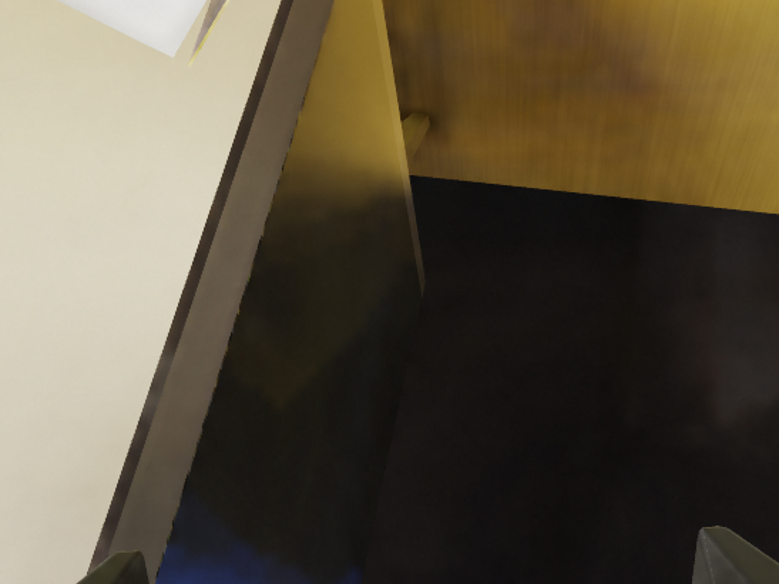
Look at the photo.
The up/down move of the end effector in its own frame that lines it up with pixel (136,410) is 84 mm down.
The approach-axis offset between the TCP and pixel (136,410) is 162 mm.
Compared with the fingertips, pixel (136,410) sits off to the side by 82 mm to the left.
